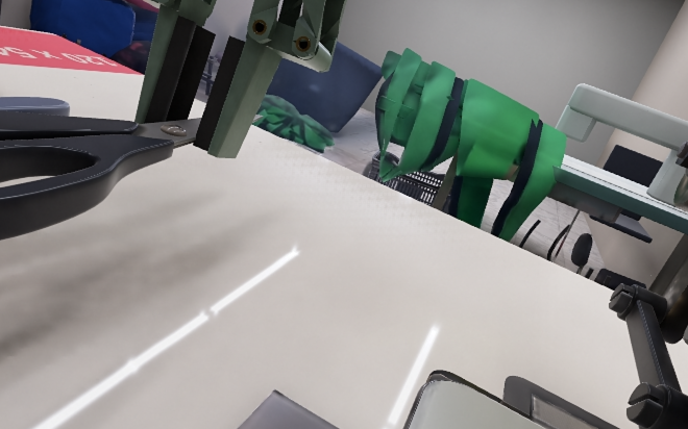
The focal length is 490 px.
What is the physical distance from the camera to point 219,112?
8.40 inches

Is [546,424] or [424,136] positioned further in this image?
[424,136]

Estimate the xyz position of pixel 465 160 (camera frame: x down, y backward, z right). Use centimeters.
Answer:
(-14.6, -133.2, 33.0)

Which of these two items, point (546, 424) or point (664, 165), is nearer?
point (546, 424)

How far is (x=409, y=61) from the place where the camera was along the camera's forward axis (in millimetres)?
1361

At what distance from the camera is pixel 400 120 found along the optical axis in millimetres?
1368

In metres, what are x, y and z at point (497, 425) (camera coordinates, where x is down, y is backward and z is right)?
(0.079, -0.182, 0.057)

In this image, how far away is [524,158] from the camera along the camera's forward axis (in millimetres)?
1236

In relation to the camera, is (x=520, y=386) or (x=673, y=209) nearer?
(x=520, y=386)

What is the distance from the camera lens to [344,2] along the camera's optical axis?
0.222m

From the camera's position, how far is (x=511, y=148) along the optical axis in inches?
49.84

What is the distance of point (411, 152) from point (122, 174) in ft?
3.962

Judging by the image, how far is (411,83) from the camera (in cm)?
135.7

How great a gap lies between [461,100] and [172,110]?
1180 mm

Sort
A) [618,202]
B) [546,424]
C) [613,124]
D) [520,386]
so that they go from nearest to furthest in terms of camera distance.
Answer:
[546,424]
[520,386]
[618,202]
[613,124]

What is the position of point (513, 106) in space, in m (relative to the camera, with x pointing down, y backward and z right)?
(-0.278, -1.265, 0.437)

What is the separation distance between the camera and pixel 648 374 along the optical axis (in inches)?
4.31

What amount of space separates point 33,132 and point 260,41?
90 millimetres

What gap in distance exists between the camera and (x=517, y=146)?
4.133 ft

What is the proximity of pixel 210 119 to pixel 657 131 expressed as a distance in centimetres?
143.6

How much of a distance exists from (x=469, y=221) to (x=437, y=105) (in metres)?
0.351

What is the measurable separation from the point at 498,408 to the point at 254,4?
188 mm

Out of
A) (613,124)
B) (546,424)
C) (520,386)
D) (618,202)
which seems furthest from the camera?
(613,124)
